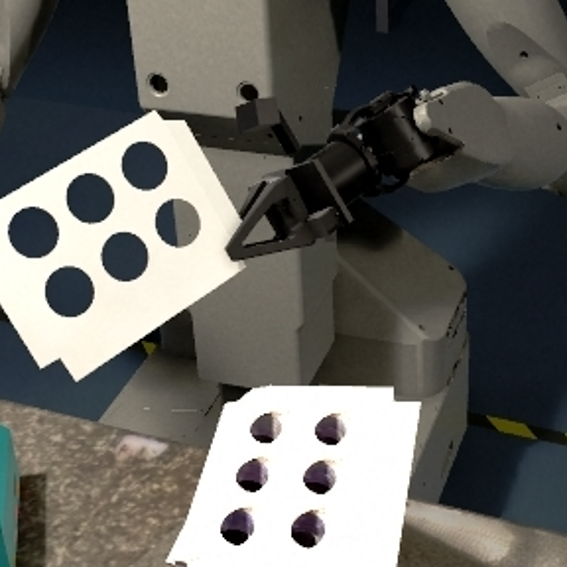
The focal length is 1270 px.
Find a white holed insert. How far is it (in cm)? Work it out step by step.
Position in the image: (111, 325)
Edge pixels: (5, 311), (217, 179)
Apparent size = √((217 − 5)² + (311 − 179)²) = 250 px
Real size ≈ 22.4 cm
Distance = focal length × real size / apparent size = 1270 × 22.4 / 250 = 113.8 cm
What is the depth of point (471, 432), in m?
2.290
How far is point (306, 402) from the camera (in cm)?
113.5
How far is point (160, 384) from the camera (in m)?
2.043
